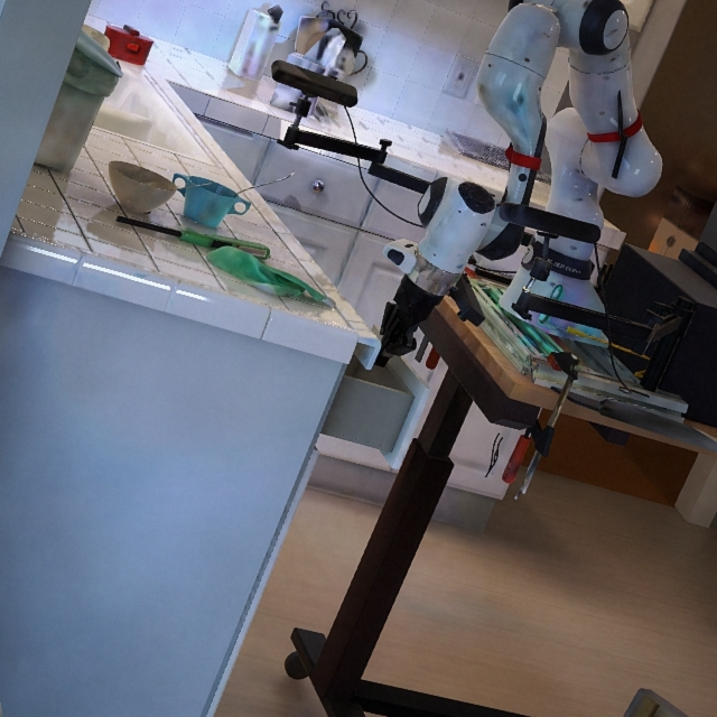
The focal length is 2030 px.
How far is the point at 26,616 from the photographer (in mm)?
3277

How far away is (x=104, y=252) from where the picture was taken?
3.128m

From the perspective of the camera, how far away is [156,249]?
3271 millimetres

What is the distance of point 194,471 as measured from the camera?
10.721 ft

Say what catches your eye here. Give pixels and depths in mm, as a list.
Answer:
- blue cup [202,202]: 3532 mm
- green cloth [252,270]: 3303 mm
- green lighter [184,235]: 3383 mm
- bowl [150,195]: 3417 mm

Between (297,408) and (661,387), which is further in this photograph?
(661,387)

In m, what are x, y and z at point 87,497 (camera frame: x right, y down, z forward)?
(-0.431, 0.222, 3.232)

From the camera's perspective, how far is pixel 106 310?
10.257 feet

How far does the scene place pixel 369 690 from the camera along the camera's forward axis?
13.066 ft

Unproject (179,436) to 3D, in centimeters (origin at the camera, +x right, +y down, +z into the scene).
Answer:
(-28.5, 12.4, 323.8)

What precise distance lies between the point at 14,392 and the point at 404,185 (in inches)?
43.29

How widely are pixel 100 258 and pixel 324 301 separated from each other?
16.76 inches

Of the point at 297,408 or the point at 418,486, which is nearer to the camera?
the point at 297,408

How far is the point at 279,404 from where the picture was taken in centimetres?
326.8

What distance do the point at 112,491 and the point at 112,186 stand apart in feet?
1.794

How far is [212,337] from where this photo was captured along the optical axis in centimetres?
319.2

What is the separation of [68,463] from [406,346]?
595mm

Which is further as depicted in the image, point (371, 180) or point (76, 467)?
point (371, 180)
